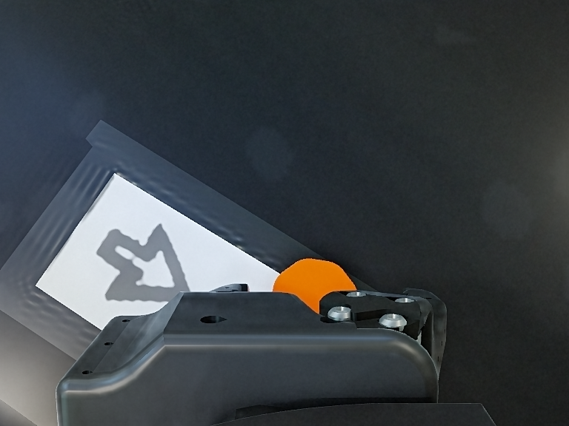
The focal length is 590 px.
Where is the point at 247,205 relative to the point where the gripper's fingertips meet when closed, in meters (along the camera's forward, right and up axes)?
(0.039, -0.017, 0.030)

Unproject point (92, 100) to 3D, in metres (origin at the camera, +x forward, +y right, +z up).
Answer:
(0.250, -0.081, 0.047)

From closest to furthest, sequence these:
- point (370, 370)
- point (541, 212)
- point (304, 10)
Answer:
point (370, 370), point (541, 212), point (304, 10)

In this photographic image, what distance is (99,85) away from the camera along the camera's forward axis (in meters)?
0.252

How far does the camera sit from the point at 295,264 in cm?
21.1

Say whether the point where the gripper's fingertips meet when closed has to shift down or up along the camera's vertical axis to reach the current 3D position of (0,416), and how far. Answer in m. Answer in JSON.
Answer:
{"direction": "down", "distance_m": 0.047}

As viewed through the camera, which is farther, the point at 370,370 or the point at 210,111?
the point at 210,111

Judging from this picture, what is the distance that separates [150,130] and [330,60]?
0.269 feet

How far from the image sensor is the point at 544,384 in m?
0.219

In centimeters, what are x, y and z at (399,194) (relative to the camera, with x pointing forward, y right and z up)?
(23.9, 4.6, 0.8)

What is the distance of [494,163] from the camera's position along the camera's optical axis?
243 millimetres

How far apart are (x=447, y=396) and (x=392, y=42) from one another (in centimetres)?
14.8

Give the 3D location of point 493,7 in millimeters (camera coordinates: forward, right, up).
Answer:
(262, 92, 91)

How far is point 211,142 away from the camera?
24.5 cm

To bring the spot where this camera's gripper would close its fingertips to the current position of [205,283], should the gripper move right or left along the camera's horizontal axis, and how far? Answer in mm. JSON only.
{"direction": "left", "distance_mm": 32}

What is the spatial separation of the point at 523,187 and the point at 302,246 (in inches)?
3.64

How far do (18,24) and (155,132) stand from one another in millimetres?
82

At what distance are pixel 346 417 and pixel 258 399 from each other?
17 mm

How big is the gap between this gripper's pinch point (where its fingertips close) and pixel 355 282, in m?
0.040

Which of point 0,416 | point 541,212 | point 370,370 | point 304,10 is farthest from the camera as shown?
point 304,10

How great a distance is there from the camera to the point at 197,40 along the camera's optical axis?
0.258m

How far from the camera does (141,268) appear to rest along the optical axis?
23.1 cm

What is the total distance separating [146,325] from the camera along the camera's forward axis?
0.120 metres

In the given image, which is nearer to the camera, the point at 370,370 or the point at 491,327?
the point at 370,370

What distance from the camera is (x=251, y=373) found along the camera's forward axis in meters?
0.098

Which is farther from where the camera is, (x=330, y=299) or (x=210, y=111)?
(x=210, y=111)

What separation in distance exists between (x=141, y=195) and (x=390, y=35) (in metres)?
0.127
